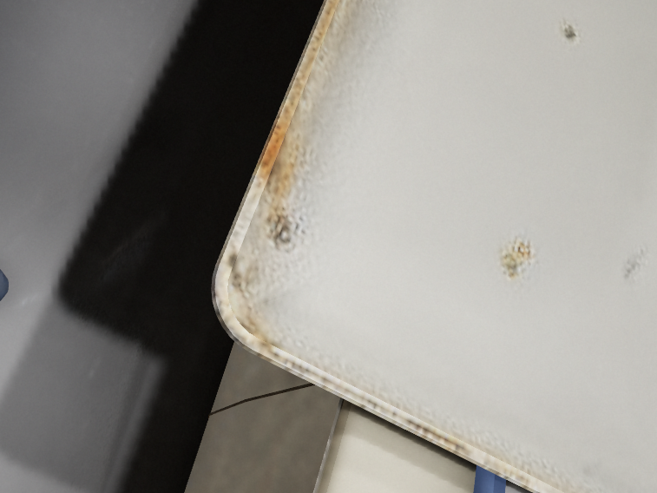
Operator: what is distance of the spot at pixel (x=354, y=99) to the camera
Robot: 15.7 centimeters
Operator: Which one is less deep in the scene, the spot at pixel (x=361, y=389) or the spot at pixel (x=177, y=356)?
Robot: the spot at pixel (x=361, y=389)
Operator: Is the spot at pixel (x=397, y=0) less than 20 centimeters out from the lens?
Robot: yes
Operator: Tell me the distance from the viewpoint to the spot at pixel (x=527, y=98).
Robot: 18.3 centimeters
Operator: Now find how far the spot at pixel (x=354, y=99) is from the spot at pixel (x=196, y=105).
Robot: 13.0 centimeters
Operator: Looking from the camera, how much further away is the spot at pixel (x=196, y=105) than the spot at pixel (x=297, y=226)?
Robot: 13.3 centimeters
